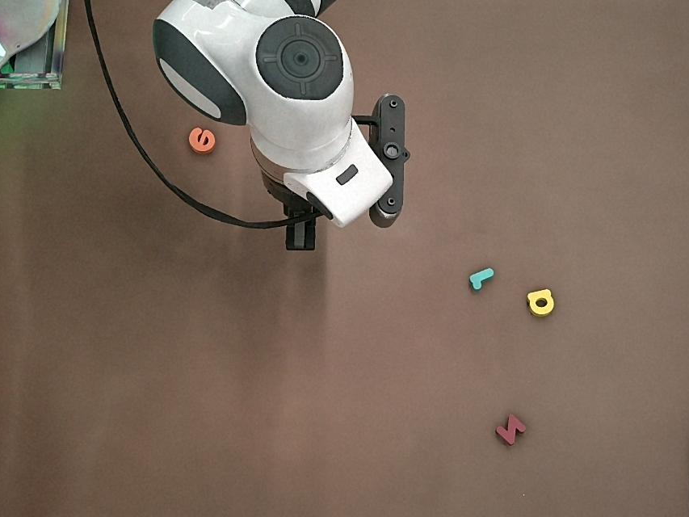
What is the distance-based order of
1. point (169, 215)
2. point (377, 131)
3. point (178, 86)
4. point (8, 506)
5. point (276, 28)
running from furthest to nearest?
point (169, 215) → point (8, 506) → point (377, 131) → point (178, 86) → point (276, 28)

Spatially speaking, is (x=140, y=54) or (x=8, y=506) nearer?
(x=8, y=506)

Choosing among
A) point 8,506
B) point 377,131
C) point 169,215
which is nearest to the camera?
point 377,131

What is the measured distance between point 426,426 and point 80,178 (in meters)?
0.445

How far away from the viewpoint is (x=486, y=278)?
1.599 m

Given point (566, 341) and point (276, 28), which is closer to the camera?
point (276, 28)

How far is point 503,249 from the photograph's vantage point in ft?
5.310

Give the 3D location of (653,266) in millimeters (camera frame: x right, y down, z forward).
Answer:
(320, 9, 1616)

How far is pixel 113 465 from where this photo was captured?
1536 millimetres

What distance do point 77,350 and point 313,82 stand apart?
49.0cm

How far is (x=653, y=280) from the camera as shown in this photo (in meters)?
1.611

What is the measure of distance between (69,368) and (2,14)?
372mm

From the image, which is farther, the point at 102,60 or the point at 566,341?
the point at 566,341

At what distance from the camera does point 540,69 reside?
5.534 ft

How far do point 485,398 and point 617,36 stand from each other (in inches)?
17.15

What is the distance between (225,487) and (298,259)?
0.247 meters

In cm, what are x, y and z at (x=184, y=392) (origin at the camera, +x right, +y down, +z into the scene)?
(-16.0, 13.4, 156.2)

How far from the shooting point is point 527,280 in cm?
160.8

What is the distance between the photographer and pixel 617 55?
5.559 feet

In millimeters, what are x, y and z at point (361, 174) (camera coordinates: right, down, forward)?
(15, -72, 1344)

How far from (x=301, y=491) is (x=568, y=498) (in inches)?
10.34

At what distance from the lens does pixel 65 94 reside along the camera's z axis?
166.4 cm

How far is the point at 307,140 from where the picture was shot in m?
1.267
